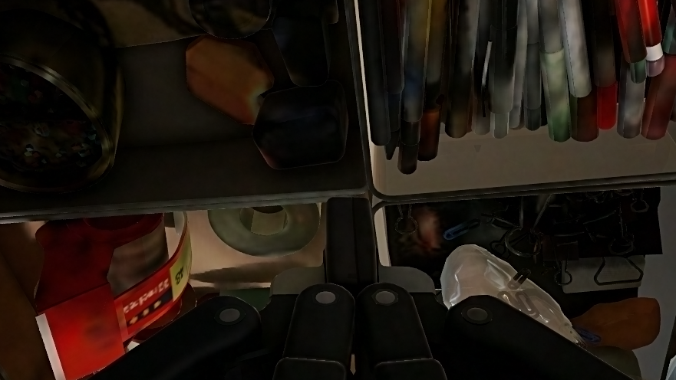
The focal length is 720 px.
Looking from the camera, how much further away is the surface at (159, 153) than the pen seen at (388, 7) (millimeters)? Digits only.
96

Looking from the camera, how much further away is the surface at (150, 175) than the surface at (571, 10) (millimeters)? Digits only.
74

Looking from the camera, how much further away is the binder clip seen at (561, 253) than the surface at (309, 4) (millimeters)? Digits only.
61

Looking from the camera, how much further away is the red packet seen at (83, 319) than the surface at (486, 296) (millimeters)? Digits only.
180

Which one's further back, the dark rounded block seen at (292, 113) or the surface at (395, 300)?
dark rounded block seen at (292, 113)

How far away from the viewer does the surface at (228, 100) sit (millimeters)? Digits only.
346

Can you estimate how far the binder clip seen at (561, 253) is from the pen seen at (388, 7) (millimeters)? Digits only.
168

